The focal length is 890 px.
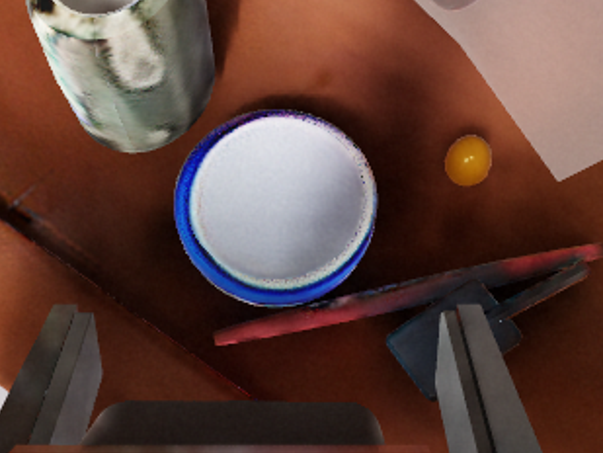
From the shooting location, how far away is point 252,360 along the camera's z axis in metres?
0.201

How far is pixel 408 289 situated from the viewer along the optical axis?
203 mm

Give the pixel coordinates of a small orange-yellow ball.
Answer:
(463,157)

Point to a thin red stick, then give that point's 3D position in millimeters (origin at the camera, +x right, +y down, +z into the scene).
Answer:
[399,295], at (22, 16, 202)

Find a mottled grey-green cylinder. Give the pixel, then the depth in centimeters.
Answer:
(108, 8), 21.1 centimeters

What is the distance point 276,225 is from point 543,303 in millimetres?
65

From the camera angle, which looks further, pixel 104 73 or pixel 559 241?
pixel 559 241

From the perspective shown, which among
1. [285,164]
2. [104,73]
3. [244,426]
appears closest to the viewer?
[244,426]

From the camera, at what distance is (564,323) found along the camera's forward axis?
0.204 meters

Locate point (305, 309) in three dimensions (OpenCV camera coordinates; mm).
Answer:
(1, 19, 202)

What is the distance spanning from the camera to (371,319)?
8.05 inches

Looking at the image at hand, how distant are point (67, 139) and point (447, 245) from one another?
97 millimetres

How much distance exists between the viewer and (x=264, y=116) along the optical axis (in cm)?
20.8

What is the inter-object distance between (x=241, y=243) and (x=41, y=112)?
68mm

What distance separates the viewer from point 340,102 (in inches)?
8.90

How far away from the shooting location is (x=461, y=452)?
0.440 feet

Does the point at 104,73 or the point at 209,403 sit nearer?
the point at 209,403

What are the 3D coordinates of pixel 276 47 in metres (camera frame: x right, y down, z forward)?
(-0.007, -0.045, 0.232)

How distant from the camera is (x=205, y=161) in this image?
0.204m
